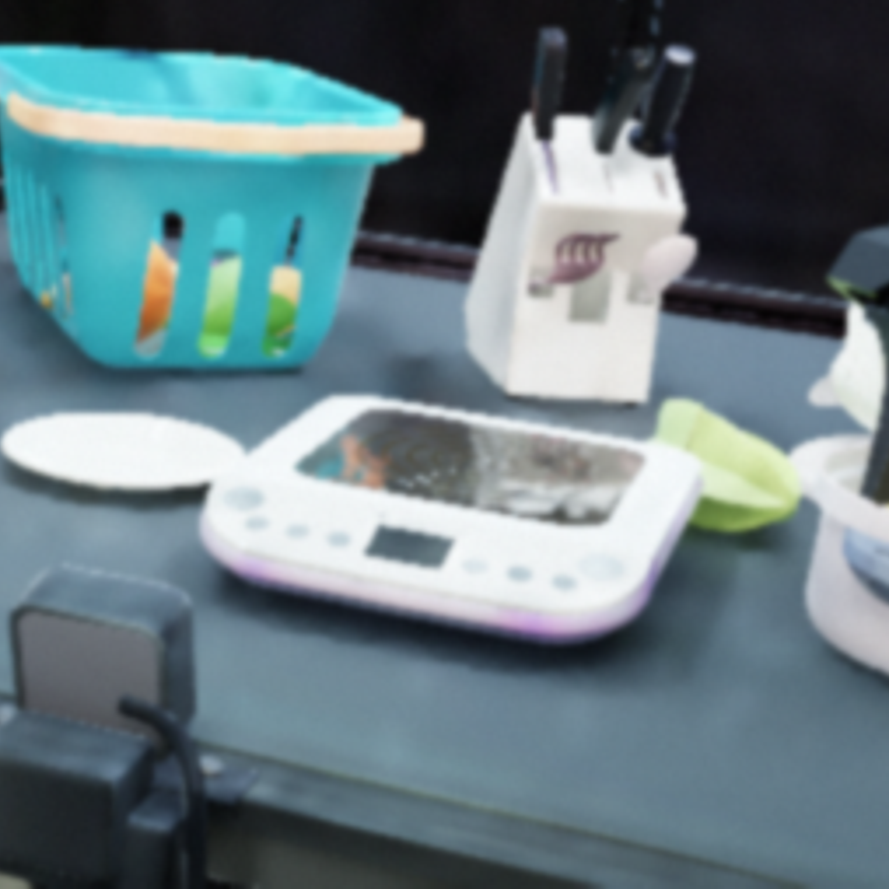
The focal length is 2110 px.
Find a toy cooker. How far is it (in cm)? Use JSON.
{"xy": [362, 530], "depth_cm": 71.4}
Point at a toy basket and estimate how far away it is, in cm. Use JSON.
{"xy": [194, 120], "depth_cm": 94.4}
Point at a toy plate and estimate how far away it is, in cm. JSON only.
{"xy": [92, 456], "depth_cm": 86.2}
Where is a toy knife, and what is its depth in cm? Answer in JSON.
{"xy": [544, 124], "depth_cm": 98.9}
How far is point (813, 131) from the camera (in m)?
1.224
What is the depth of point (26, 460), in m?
0.823
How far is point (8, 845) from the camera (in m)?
0.565
